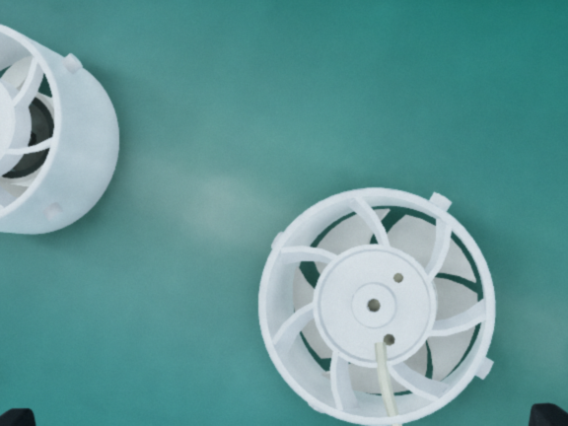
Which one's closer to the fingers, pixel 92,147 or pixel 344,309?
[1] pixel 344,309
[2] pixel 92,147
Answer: 1
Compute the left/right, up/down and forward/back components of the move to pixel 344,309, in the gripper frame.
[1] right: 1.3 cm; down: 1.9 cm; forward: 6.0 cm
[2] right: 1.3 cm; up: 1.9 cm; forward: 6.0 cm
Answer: 1
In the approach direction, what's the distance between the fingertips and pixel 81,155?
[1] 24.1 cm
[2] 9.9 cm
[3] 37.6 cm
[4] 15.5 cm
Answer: 2
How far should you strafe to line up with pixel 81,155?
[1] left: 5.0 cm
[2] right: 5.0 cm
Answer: 1
